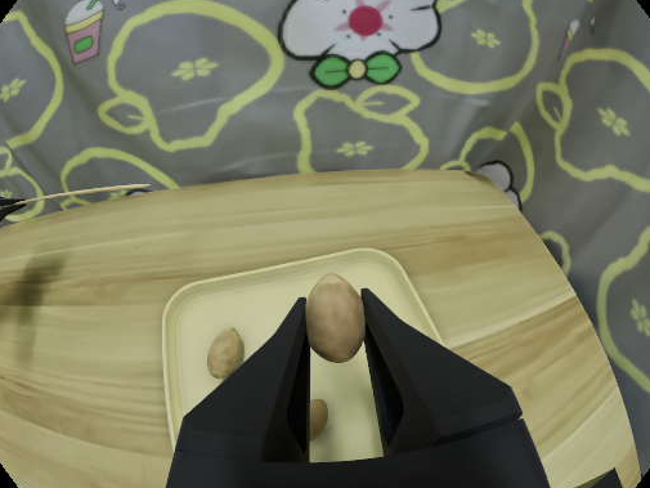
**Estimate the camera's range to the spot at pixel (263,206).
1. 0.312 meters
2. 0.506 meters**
1

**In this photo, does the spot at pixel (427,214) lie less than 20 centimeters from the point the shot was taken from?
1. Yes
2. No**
2

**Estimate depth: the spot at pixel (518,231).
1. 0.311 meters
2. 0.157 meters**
1

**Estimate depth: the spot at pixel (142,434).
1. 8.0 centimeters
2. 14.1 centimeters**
2

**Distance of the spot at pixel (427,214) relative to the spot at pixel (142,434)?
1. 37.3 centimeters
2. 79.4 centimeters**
1

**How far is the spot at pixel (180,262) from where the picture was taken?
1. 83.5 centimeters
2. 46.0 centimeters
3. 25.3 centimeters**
3

